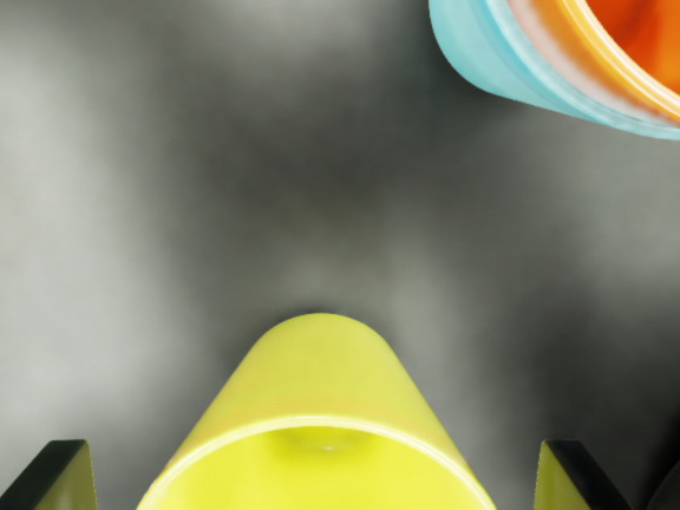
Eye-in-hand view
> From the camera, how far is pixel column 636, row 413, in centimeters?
Close to 18.9cm.
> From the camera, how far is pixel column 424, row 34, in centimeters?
Close to 15.5cm.
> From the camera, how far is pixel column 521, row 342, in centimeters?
Close to 18.1cm.
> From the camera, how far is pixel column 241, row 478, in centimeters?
Close to 15.7cm.
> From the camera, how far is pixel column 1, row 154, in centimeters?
Close to 16.1cm.
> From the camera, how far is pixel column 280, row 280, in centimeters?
Close to 17.3cm.
